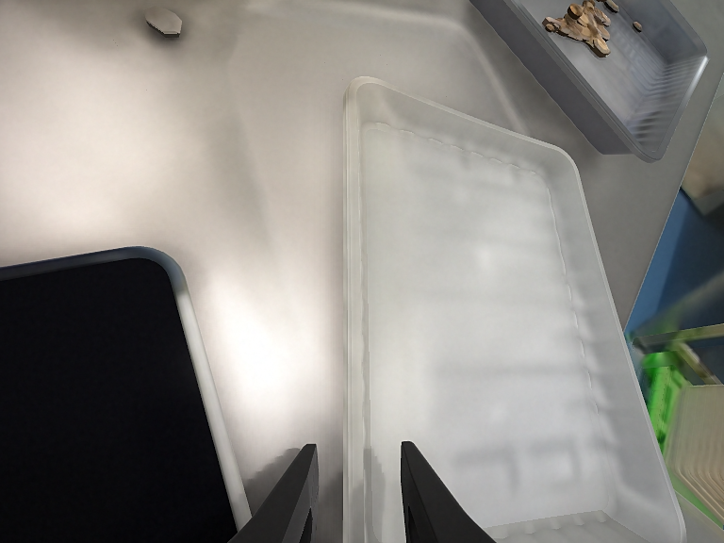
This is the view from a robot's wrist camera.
Input: Would a 400 mm advance of the TCP along its approach vector fall short of the slices?
Output: No
Input: left/right + up/down from the tool axis to the slices
I need it in millimetres.
Output: right 167 and up 171
Input: How far do I shift left or right to line up with the small flat chip? I need it in millimetres.
Output: left 74
Input: Looking down from my wrist, is the spot at pixel (207, 289) off to my left?
Output: Yes
Input: Along the approach axis only, how far from the fingertips to the small flat chip? I need it in millimetres. Leave out the unit.
Output: 75
Input: teleop check: sideways distance from claw to the spot at pixel (600, 332)? I need it in millimetres.
Output: right 110
Input: Along the gripper's pointing direction, would the spot at pixel (600, 332) lie beyond a 100 mm advance?
Output: No
